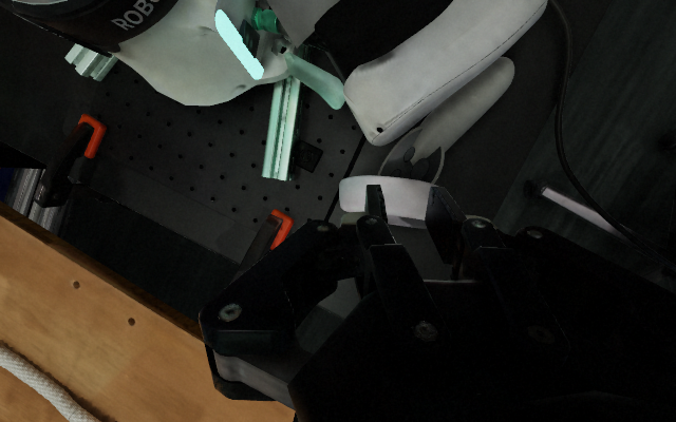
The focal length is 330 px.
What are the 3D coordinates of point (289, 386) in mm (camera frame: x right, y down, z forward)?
(-11, 39, 73)

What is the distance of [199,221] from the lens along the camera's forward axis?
1.197 ft

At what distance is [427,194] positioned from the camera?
24.9cm

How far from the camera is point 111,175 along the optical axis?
37.5cm

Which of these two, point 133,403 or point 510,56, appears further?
point 133,403

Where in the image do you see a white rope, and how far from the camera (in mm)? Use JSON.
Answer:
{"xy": [49, 392], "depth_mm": 393}

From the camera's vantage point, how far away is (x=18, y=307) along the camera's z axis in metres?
0.407

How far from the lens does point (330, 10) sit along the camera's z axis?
0.743 ft

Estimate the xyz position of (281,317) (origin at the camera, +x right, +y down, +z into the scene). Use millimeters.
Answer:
(-14, 26, 82)

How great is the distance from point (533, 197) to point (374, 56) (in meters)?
0.903

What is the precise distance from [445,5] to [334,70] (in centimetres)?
12.7

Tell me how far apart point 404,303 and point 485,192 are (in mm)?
276

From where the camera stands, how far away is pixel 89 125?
348 millimetres

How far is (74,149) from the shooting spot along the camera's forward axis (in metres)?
0.340

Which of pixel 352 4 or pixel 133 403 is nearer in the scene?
pixel 352 4

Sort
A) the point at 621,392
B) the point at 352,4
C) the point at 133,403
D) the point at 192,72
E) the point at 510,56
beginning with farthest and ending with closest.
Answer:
1. the point at 133,403
2. the point at 510,56
3. the point at 192,72
4. the point at 352,4
5. the point at 621,392

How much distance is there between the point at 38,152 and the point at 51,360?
251 millimetres

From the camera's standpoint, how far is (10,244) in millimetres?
401
